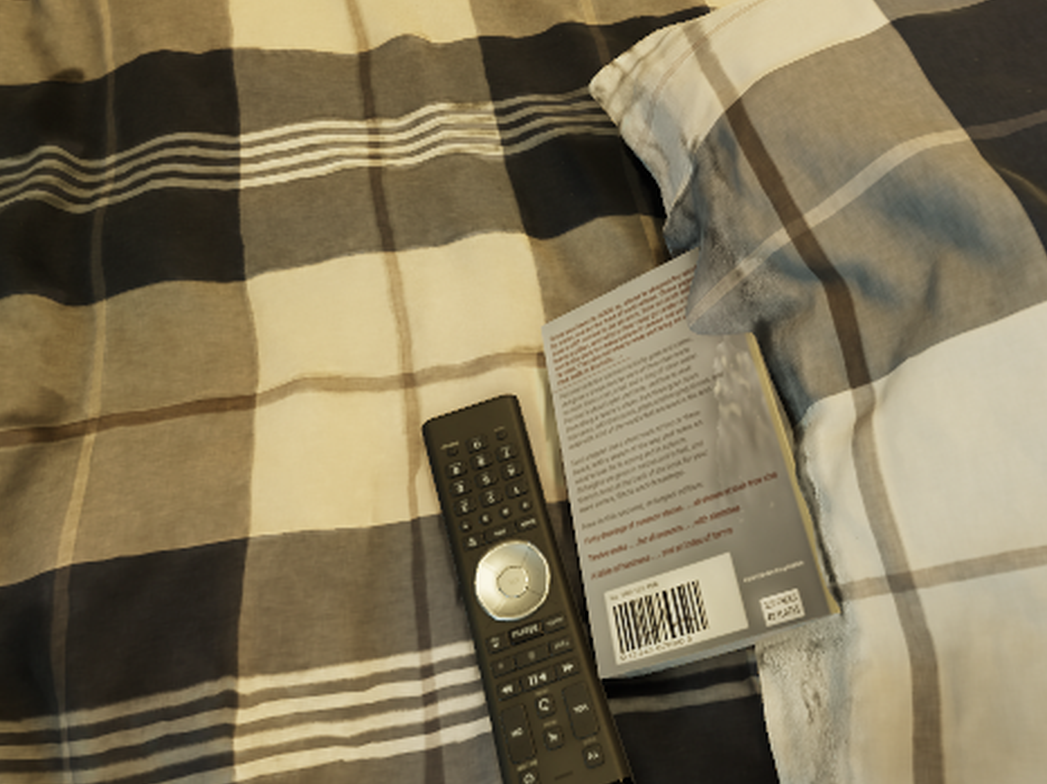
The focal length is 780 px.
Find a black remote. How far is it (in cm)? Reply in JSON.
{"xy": [484, 504], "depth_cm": 36.4}
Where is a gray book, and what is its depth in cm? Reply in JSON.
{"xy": [738, 515], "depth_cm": 31.5}
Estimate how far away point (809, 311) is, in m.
0.314
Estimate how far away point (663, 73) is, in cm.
41.0
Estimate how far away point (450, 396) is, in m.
0.405
